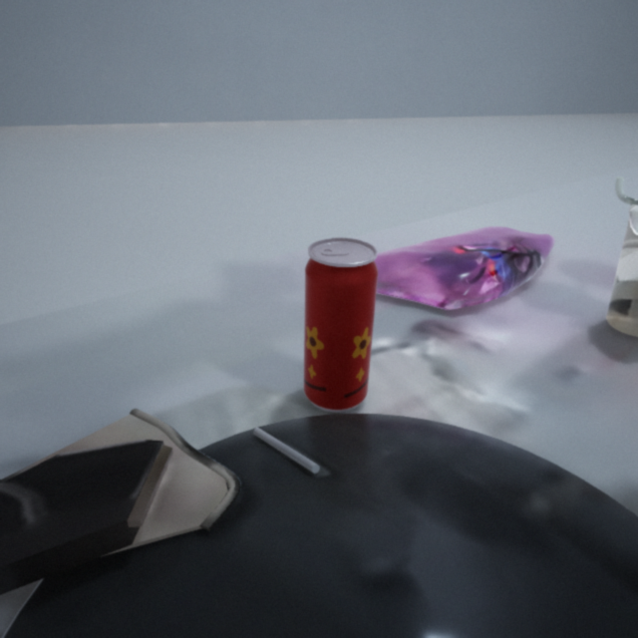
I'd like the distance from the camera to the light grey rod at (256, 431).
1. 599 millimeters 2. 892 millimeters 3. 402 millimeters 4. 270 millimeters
3. 402 millimeters
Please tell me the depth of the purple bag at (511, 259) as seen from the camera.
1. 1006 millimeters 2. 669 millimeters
2. 669 millimeters
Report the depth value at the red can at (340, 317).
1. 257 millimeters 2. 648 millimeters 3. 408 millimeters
3. 408 millimeters
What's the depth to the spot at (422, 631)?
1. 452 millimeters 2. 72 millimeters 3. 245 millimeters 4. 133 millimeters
3. 245 millimeters
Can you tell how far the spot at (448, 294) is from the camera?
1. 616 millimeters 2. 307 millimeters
1. 616 millimeters
